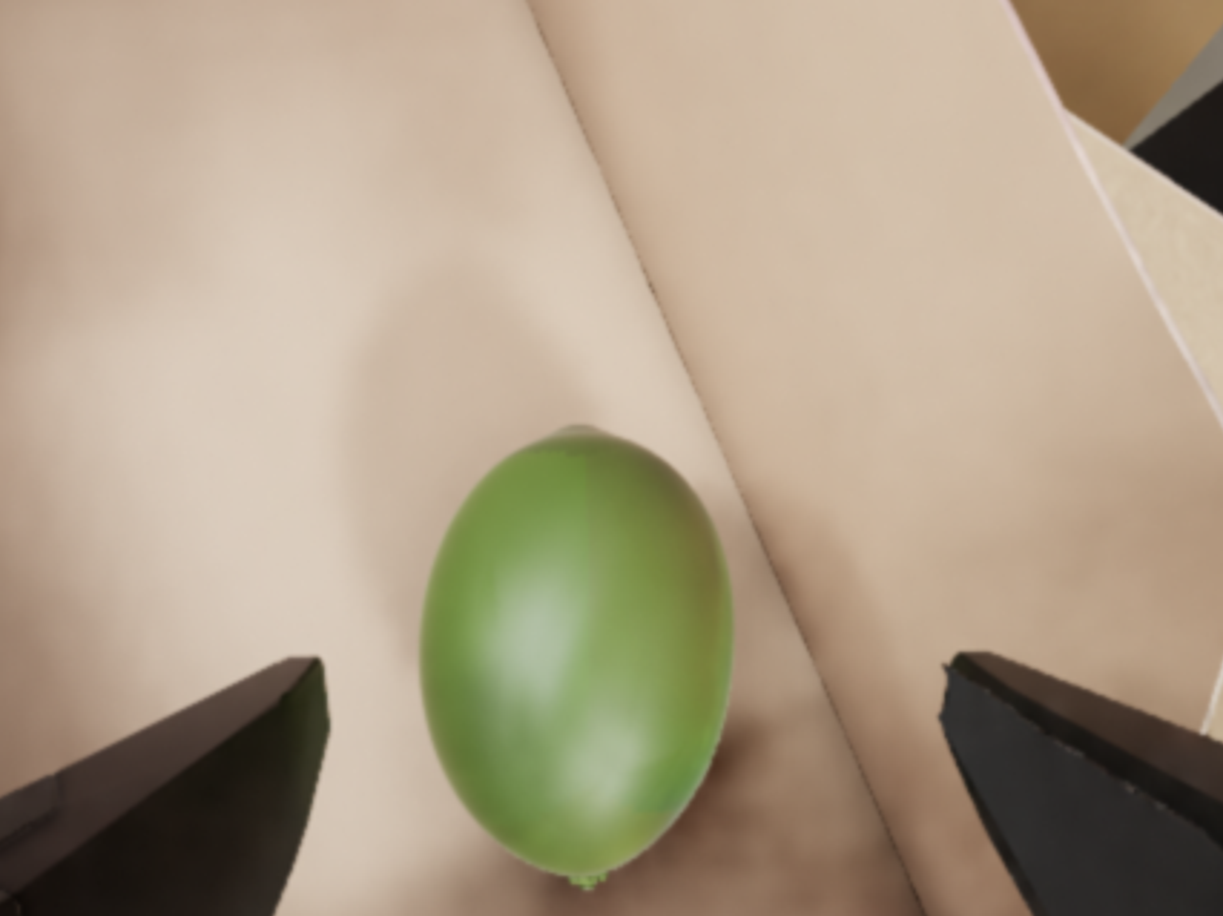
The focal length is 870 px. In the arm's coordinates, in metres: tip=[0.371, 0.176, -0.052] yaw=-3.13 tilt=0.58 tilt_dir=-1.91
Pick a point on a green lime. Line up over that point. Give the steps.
Green lime: pixel (569, 653)
Where the gripper would land: (589, 703)
Offset right in the image ≈ -0.003 m
Offset up in the image ≈ 0.008 m
Image right, in the arm's axes = (cos(yaw), sin(yaw)) = (cos(-3.13), sin(-3.13)) = (-1.000, -0.012)
Image up, in the arm's axes = (-sin(yaw), cos(yaw)) = (0.012, -1.000)
Move = offset right × image right + offset up × image up = -0.003 × (-1.000, -0.012) + 0.008 × (0.012, -1.000) = (0.003, -0.008) m
Goal = tip + move = (0.371, 0.176) + (0.003, -0.008) = (0.374, 0.168) m
Length of the move = √(0.003² + (-0.008)²) = 0.009 m
Lined up already (within 0.02 m)? 0.009 < 0.02, so yes
